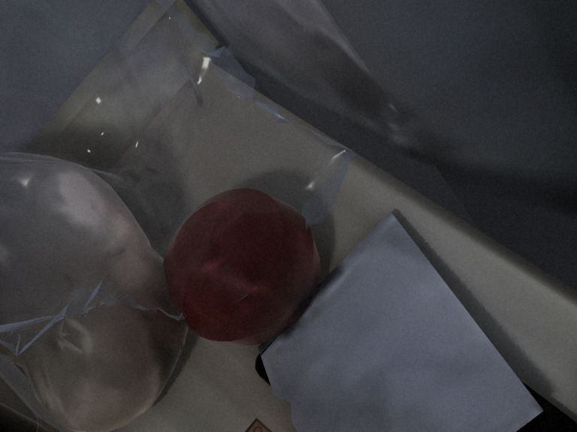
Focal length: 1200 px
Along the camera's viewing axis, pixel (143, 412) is 62.6 centimetres out.
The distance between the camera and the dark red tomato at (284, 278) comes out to 58.8 centimetres.
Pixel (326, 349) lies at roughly 59.6 centimetres from the camera.
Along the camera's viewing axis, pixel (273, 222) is 59.4 centimetres out.
